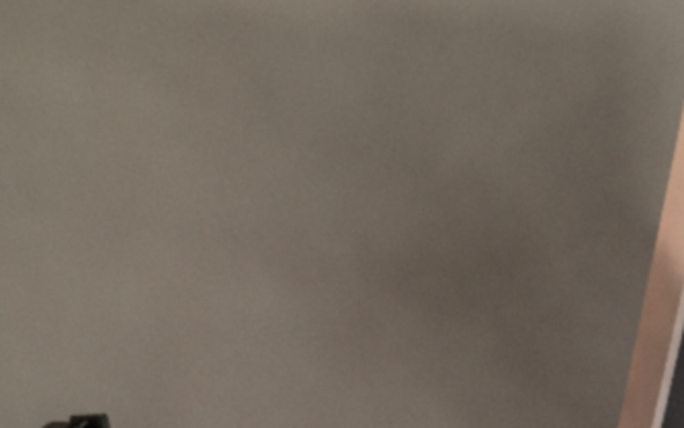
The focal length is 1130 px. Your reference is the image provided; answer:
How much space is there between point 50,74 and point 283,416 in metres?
0.05

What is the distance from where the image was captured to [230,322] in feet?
0.43

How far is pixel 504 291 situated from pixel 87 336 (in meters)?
0.06

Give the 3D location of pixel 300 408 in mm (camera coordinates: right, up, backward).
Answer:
(-5, -23, -132)

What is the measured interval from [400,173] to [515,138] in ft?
0.04

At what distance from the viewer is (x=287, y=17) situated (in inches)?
4.53

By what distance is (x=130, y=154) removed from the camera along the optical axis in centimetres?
13.0

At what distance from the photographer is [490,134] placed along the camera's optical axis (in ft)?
0.36

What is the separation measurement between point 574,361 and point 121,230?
0.181ft

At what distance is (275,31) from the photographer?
0.382 ft

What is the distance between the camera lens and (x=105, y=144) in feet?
0.43

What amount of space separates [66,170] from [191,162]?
18mm

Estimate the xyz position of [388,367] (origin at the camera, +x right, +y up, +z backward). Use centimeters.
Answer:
(0.5, -1.7, -12.5)

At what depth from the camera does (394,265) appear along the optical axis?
120 mm

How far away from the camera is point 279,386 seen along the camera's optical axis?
0.435 ft

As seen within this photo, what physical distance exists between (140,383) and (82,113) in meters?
0.04

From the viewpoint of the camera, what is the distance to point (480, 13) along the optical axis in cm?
10.6

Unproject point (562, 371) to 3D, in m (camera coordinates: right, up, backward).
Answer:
(0.023, -0.016, -0.115)
